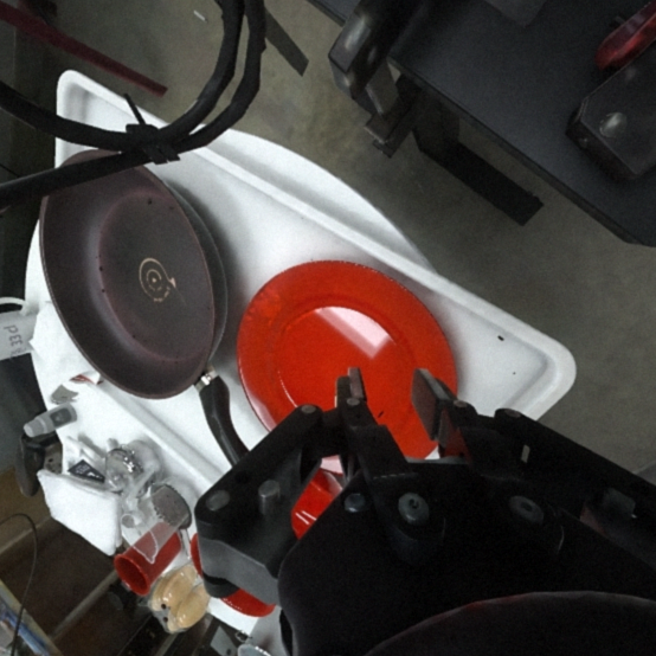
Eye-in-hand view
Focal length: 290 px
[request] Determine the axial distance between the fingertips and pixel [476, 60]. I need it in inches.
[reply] 1.9 in
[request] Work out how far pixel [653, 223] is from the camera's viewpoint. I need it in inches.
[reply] 6.2 in
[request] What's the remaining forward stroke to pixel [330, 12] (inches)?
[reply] 3.3 in
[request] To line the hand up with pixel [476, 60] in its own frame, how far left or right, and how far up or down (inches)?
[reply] right by 2.1 in, then up by 7.1 in
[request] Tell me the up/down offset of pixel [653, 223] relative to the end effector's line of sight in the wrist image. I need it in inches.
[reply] up by 3.5 in
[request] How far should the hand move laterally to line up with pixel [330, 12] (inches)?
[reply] left by 1.2 in
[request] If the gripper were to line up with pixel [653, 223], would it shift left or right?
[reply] right
